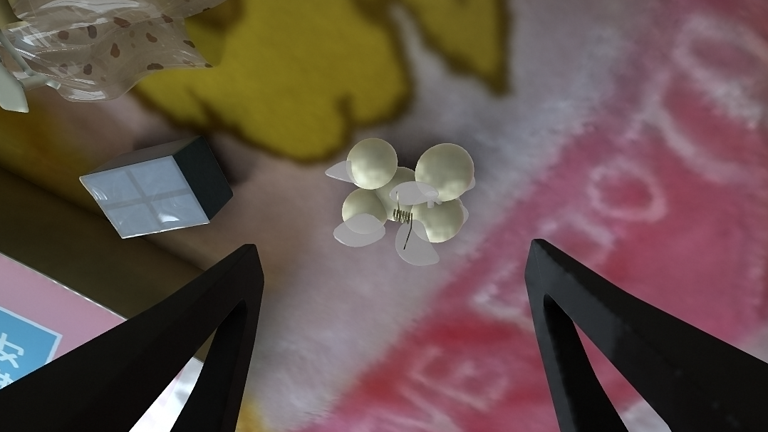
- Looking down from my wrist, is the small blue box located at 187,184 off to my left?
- yes
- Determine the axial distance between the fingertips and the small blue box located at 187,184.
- 1.6 inches
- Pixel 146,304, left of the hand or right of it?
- left
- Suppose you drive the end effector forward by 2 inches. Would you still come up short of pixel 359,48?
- yes
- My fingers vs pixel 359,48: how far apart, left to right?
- left 0.5 inches
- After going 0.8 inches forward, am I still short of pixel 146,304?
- yes
